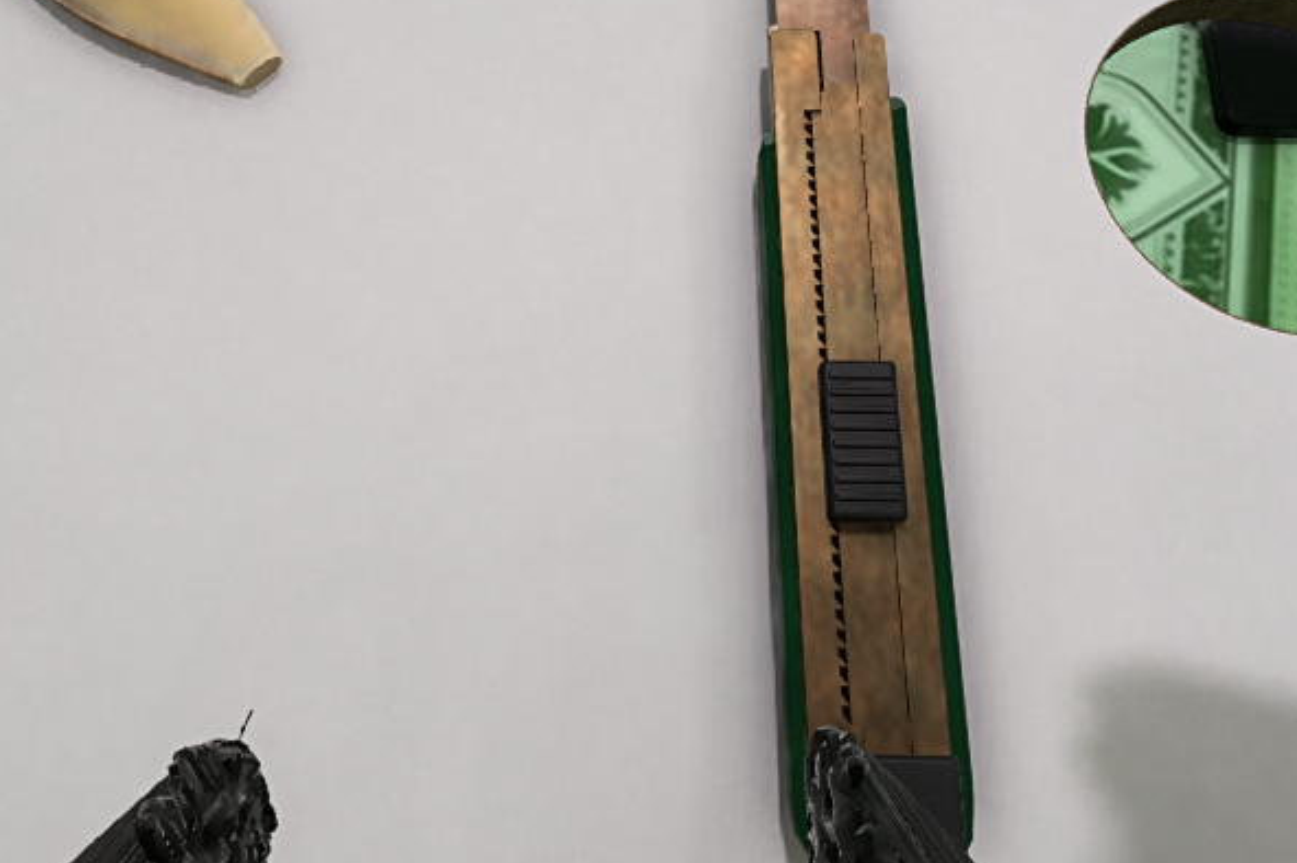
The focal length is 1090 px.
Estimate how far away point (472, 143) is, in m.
0.22
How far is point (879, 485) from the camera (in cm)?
17.8
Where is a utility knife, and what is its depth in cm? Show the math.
Position in the image: (842, 491)
Opposite edges: (766, 379), (931, 364)
Size in pixels = √((931 − 766)² + (379 − 364)²) = 166 px
True size ≈ 2.9 cm
Distance from the camera = focal length × true size ÷ size in pixels = 1090 × 2.9 ÷ 166 = 19.0 cm
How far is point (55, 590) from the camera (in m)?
0.19
